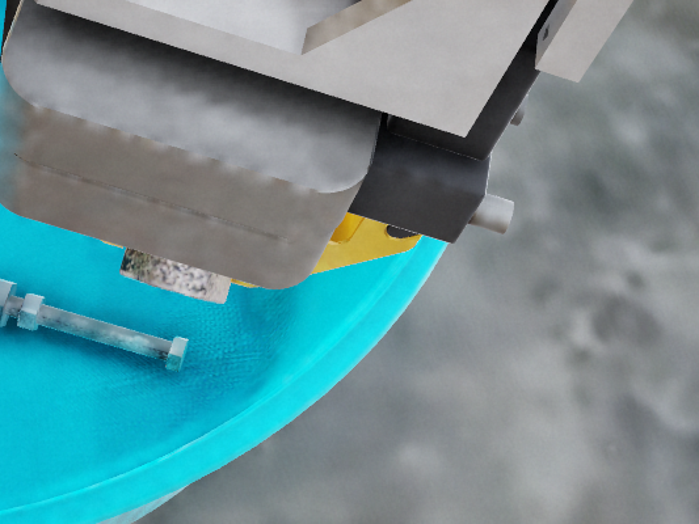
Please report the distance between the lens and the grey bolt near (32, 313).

about 487 millimeters

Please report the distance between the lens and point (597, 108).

about 565 millimeters

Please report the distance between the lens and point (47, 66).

about 178 millimeters

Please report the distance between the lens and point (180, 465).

about 342 millimeters

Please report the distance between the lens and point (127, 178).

about 183 millimeters

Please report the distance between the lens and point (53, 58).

about 179 millimeters

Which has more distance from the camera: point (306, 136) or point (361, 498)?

point (361, 498)

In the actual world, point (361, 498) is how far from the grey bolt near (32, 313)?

about 111 millimeters

